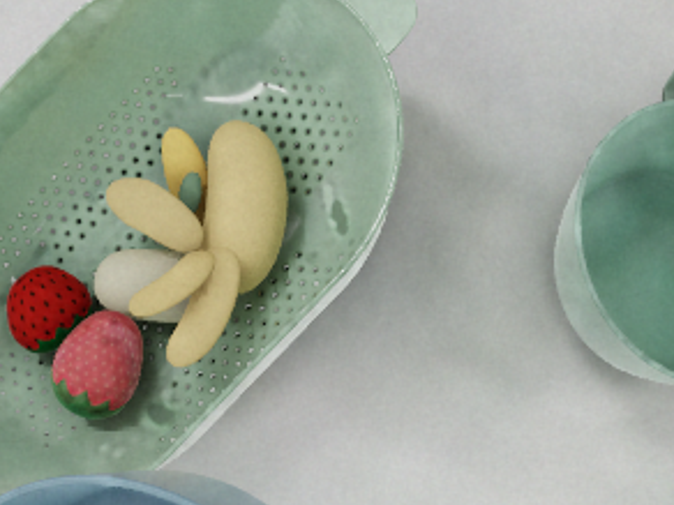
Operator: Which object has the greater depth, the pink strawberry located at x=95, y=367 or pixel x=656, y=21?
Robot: pixel x=656, y=21
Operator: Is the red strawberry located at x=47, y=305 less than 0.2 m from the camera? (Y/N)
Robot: N
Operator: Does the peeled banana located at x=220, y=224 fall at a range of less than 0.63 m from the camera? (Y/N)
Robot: Y
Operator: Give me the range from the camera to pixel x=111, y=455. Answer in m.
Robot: 0.329 m
